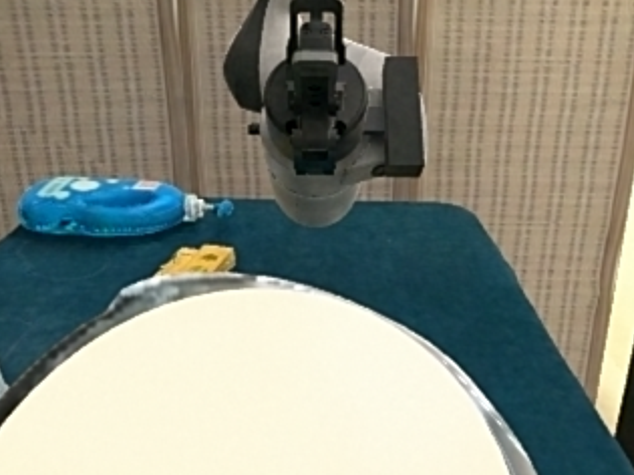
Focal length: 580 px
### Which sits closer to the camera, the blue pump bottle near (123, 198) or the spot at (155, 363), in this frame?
spot at (155, 363)

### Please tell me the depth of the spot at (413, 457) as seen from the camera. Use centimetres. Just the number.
9.5

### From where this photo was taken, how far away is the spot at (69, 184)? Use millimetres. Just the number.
839

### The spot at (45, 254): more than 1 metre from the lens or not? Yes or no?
no

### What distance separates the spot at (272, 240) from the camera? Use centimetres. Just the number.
83.5

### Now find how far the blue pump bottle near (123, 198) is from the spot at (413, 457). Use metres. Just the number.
0.790

